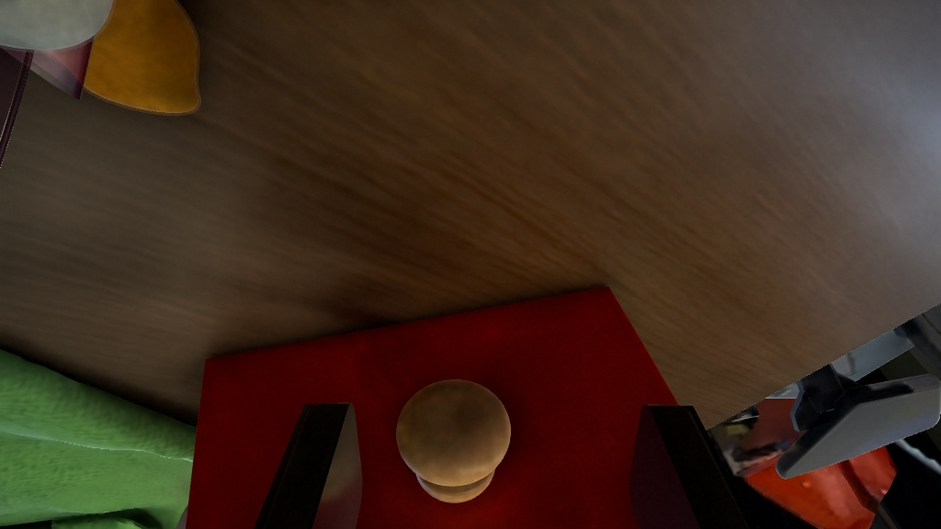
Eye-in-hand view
<question>How far must the fingertips go to be at pixel x=22, y=442?</question>
<answer>Distance is 13.9 cm.</answer>
<question>gripper axis vs pixel x=883, y=148: inside 5 cm?</question>
<answer>no</answer>
<question>Is pixel x=667, y=69 less than 4 cm from where the fingers end?</question>
<answer>no</answer>
<question>What distance along the pointing axis separates the jaws from pixel x=883, y=148?</question>
<answer>7.5 cm or so.</answer>
